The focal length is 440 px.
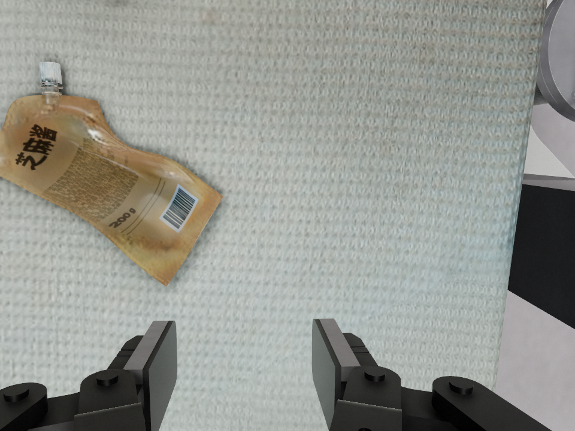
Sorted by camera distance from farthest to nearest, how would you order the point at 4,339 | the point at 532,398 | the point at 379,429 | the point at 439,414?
the point at 532,398 > the point at 4,339 > the point at 439,414 > the point at 379,429

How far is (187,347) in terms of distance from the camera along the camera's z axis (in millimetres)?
394

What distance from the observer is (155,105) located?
0.36 m

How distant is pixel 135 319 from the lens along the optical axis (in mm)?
388

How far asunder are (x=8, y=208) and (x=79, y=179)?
0.08m

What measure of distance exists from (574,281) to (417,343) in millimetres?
198

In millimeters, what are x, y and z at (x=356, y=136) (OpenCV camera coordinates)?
(56, -66, 373)

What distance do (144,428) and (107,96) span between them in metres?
0.34

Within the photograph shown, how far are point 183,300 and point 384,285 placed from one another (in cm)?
17.7

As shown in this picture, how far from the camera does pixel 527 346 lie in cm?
118.8

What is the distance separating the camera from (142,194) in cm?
34.5

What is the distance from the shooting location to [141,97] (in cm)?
36.0

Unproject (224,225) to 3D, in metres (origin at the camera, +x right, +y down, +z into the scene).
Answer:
(-0.054, 0.009, 0.379)

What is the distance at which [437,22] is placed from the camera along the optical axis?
363 millimetres

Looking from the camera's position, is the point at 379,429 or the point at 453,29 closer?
the point at 379,429

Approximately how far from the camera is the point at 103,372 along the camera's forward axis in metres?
0.10

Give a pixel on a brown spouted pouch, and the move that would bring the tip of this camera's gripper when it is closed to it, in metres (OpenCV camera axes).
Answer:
(159, 236), offset (-0.091, -0.028, 0.211)

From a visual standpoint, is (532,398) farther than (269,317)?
Yes
